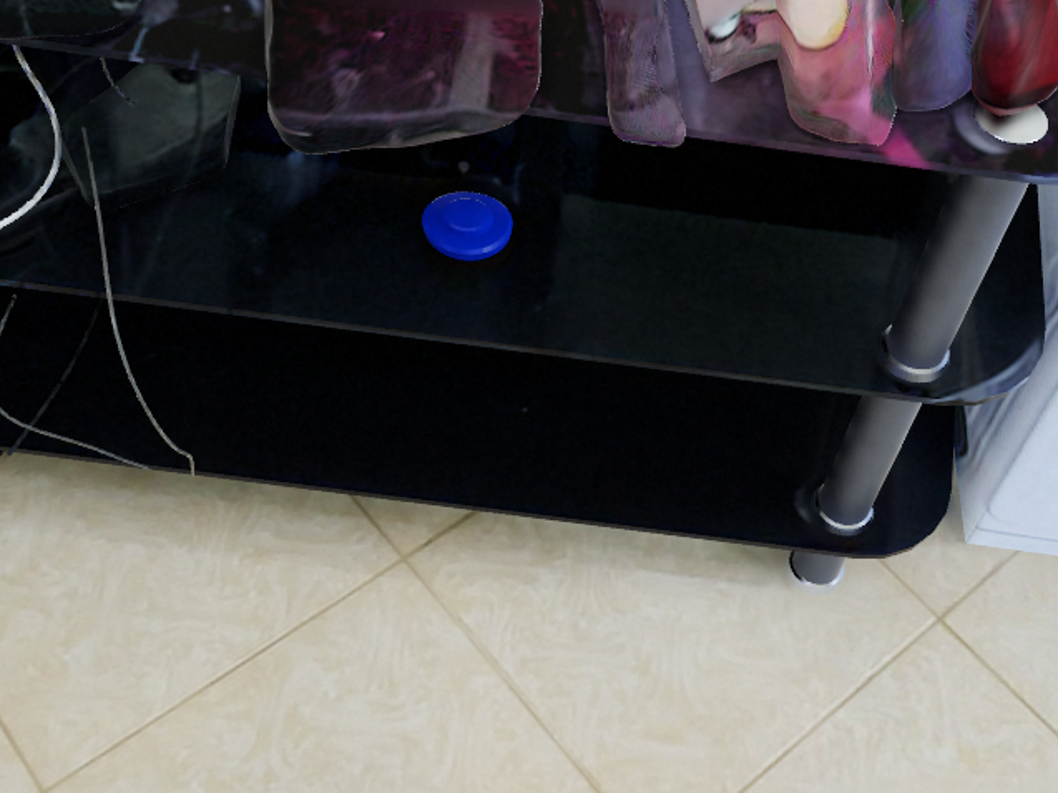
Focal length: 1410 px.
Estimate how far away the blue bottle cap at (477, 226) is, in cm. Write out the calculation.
Real span ~ 5.4 cm
Edges: (423, 226), (511, 226)
Apparent span = 511 - 423 = 88 px
Distance from the camera = focal length * real span / apparent span = 1410 * 5.4 / 88 = 86.5 cm
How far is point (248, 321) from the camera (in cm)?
106.4
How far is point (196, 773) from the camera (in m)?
0.941
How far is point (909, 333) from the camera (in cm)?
83.6
